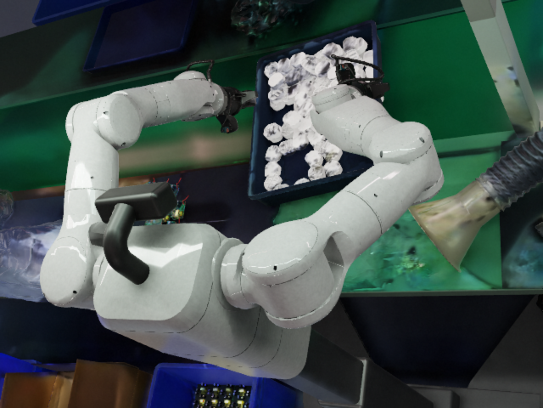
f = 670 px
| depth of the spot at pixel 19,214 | 2.3 meters |
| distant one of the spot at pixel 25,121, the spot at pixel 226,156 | The spot at pixel 25,121 |
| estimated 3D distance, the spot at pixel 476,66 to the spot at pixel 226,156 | 0.7 meters |
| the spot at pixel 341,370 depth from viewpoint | 1.4 meters |
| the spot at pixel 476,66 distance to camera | 1.6 meters |
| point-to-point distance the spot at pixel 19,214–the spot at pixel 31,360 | 0.7 meters |
